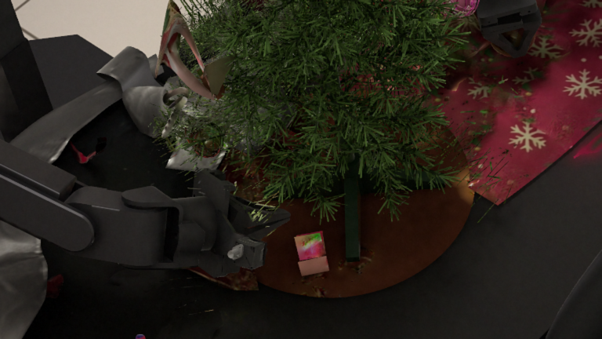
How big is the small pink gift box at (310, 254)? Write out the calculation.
Real span ≈ 4.4 cm
Endpoints: (307, 233), (314, 273)
Apparent span = sqrt((314 - 307)^2 + (273 - 233)^2) = 41 px
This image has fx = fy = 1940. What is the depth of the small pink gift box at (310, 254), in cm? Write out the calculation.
Distance from the camera = focal length * real span / apparent span = 1940 * 4.4 / 41 = 208.2 cm
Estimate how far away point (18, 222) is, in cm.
197.7
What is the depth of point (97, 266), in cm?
213.1
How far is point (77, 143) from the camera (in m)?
2.26
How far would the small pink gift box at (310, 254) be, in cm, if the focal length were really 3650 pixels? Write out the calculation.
Distance from the camera = focal length * real span / apparent span = 3650 * 4.4 / 41 = 391.7 cm
